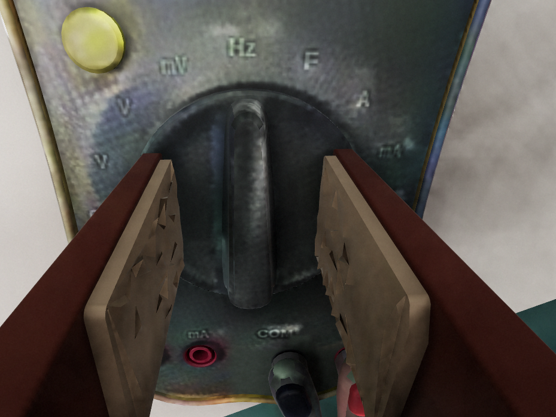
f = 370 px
[request] How far apart are the jaw tips and pixel [538, 70]?
[reply] roughly 11.7 centimetres
[request] What's the straight-line gap from fingertip to pixel [139, 26]?
[reply] roughly 3.8 centimetres
